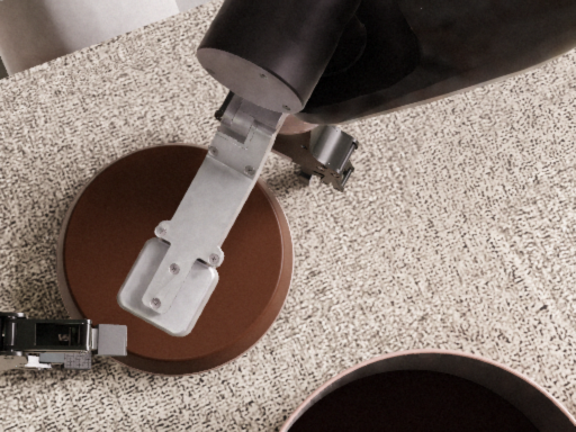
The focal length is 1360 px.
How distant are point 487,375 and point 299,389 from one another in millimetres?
124

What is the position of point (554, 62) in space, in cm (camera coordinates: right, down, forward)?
(18.3, -10.6, 93.4)

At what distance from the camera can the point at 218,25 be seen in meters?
0.63

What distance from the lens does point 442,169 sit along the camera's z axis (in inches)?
36.03

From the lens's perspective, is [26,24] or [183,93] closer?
[183,93]

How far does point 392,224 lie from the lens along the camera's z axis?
906 mm

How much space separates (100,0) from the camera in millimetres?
1215

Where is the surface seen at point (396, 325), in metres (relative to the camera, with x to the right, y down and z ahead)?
(0.071, 0.072, 0.890)

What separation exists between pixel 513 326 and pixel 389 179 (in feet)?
0.42

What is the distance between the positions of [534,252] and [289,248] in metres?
0.16

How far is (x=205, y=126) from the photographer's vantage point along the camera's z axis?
0.92 meters

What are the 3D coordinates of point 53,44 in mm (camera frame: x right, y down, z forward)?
(-213, -156, 1233)

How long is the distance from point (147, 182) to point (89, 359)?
0.394 feet

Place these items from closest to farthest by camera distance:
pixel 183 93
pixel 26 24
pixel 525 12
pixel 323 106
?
1. pixel 525 12
2. pixel 323 106
3. pixel 183 93
4. pixel 26 24

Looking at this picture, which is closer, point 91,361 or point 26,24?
point 91,361

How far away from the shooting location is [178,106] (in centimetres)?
92.0

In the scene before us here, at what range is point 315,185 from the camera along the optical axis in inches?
35.84

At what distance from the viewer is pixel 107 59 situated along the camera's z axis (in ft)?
3.04

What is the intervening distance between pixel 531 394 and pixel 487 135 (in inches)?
7.65

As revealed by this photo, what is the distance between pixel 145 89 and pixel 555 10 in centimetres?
39.2

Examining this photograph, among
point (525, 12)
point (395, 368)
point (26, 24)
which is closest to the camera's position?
point (525, 12)

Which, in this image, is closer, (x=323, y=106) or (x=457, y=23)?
(x=457, y=23)

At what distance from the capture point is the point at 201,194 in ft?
2.33
